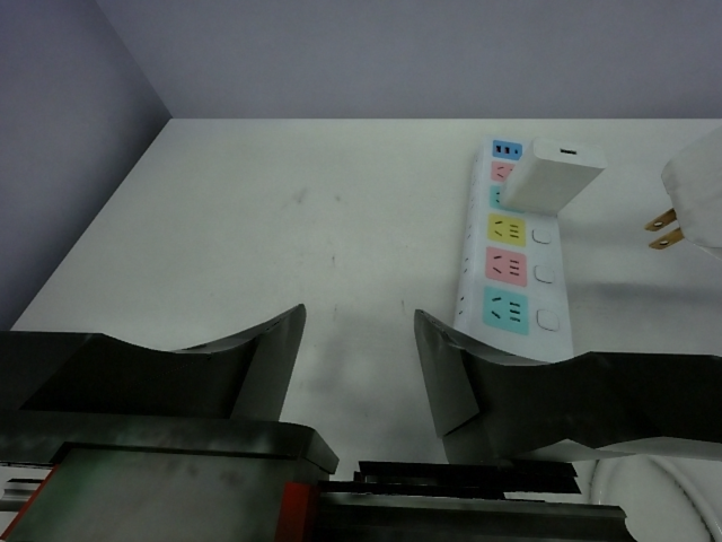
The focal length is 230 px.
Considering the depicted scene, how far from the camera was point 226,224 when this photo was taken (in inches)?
10.60

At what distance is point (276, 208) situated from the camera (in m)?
0.279

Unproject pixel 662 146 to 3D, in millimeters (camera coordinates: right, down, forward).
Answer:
(426, -176, 319)

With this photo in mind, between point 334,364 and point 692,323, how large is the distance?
1.058ft

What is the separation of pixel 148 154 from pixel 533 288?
518mm

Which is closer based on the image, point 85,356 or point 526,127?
point 85,356

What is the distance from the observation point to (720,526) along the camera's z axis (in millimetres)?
138

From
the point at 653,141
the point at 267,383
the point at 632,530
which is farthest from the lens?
the point at 653,141

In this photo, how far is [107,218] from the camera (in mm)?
277

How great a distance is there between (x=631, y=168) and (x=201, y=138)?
612mm

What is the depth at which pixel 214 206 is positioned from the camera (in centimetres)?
28.3

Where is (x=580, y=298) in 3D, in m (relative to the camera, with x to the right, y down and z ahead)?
(0.210, 0.026, 0.216)

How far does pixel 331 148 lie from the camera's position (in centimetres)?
33.3

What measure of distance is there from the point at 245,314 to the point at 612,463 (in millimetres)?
301

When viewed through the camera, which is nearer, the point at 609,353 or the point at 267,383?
the point at 609,353

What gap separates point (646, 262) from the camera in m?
0.233

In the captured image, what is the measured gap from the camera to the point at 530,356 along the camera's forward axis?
16.5cm
